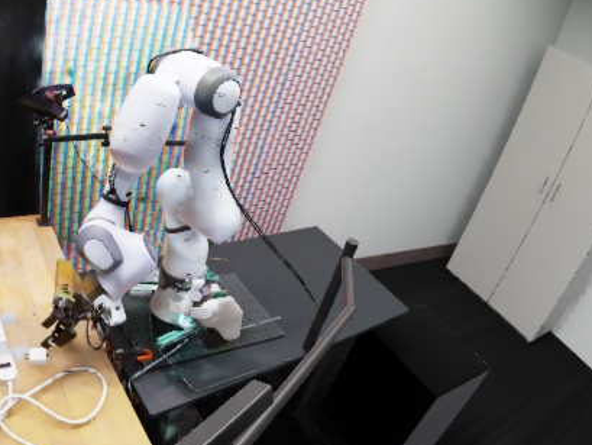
(1) Give me the range from the camera to the duct tape at <2, 348>. Answer in cm. No need to be exact. Spell it out.
Solution: one hundred six centimetres
(2) What's the depth of pixel <240, 254> in this frame (cm)? No need to be exact. Spell it out.
Solution: one hundred seventy-nine centimetres
(3) Tell me whether the white power cord at <9, 405> is closer to the camera than pixel <185, 192>.
Solution: yep
(4) Depth of pixel <62, 337> from the viewer (cm)? No need to be exact. Spell it out.
Solution: one hundred one centimetres
